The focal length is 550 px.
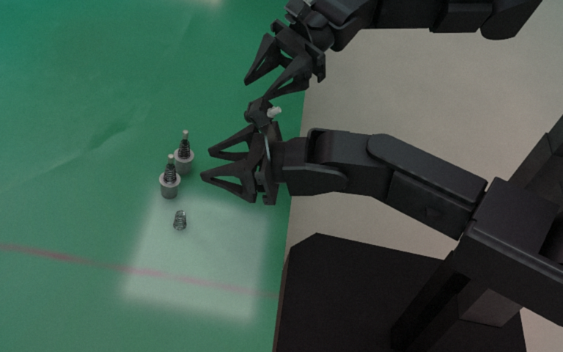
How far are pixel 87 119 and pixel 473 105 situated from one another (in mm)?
1823

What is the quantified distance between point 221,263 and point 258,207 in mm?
115

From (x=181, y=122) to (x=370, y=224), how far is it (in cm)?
103.3

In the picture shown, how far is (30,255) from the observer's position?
0.719 metres

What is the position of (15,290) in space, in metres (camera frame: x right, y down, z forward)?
(-0.330, 0.142, 0.686)

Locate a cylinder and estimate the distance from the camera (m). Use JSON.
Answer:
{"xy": [170, 191], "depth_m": 0.800}

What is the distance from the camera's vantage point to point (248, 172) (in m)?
0.697

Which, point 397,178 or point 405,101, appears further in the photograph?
point 405,101

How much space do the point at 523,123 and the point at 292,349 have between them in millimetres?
1571

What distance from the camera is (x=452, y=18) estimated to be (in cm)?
89.4

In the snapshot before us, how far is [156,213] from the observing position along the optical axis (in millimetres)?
796

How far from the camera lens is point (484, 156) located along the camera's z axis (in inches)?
83.66

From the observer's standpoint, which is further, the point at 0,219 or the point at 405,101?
the point at 405,101

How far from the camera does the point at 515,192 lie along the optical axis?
63.4 cm

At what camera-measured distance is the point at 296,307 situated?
4.265 ft

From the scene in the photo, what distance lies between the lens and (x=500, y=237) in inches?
23.52

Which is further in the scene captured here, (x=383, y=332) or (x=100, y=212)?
(x=383, y=332)

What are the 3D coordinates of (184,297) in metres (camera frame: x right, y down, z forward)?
(-0.127, 0.158, 0.721)
